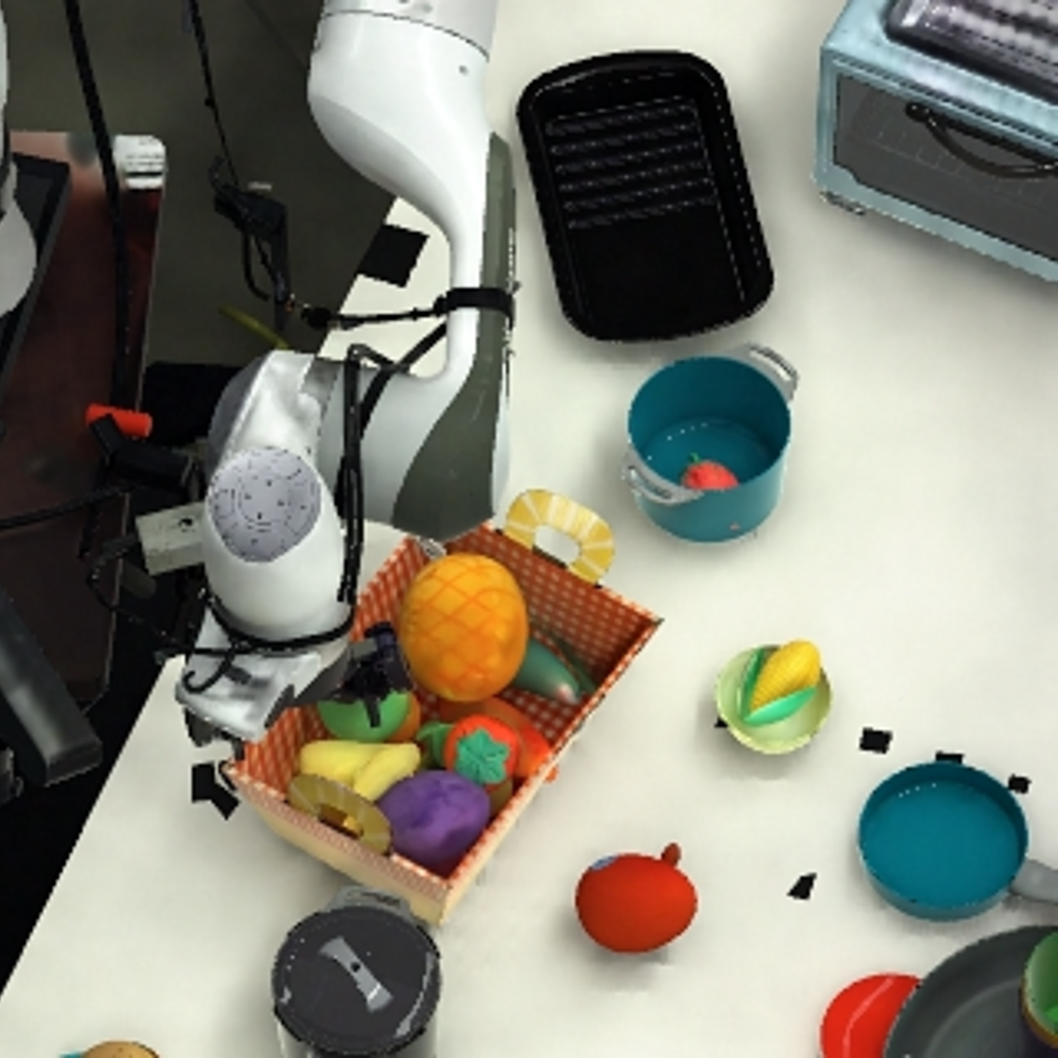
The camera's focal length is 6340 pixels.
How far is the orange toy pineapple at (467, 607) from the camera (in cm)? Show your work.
Actual span: about 10.1 cm
Edges: (446, 700), (480, 555)
Apparent span = sqrt((480 - 446)^2 + (700 - 555)^2) = 149 px
Distance = focal length * actual span / apparent span = 6340 * 10.1 / 149 = 429.8 cm
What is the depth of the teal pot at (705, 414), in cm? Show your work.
Actual span: about 13.3 cm
Edges: (692, 541), (720, 353)
Apparent span = sqrt((720 - 692)^2 + (541 - 353)^2) = 190 px
Distance = focal length * actual span / apparent span = 6340 * 13.3 / 190 = 443.8 cm
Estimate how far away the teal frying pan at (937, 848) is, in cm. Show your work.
Actual span: about 11.5 cm
Edges: (859, 856), (1027, 827)
Apparent span = sqrt((1027 - 859)^2 + (856 - 827)^2) = 170 px
Distance = focal length * actual span / apparent span = 6340 * 11.5 / 170 = 428.9 cm
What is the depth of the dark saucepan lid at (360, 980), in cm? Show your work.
Actual span: about 11.1 cm
Edges: (271, 980), (439, 980)
Apparent span = 439 - 271 = 168 px
Distance = focal length * actual span / apparent span = 6340 * 11.1 / 168 = 418.9 cm
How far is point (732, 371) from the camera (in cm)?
444.5
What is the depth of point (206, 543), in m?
3.91
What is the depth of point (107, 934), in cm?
429.7
